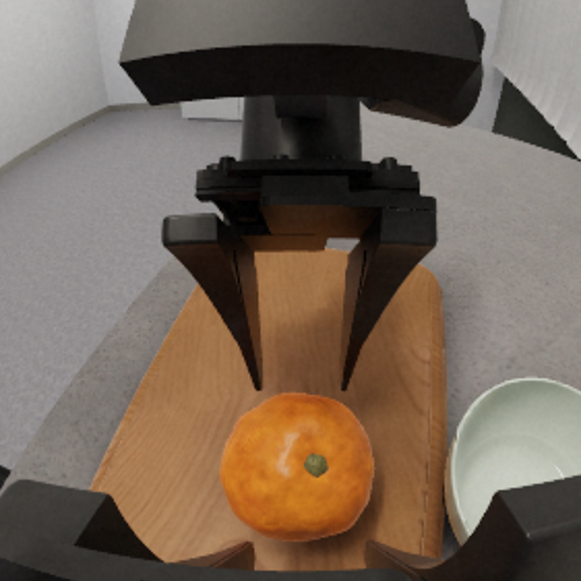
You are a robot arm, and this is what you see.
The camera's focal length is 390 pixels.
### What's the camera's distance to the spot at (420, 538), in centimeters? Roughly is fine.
18 cm

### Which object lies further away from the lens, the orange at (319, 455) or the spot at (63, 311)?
the spot at (63, 311)

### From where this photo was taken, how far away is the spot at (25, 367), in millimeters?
1270 mm

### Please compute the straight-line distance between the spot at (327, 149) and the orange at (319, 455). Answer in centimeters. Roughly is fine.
12 cm

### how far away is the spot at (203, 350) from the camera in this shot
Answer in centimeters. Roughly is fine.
28 cm

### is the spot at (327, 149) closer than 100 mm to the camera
nope

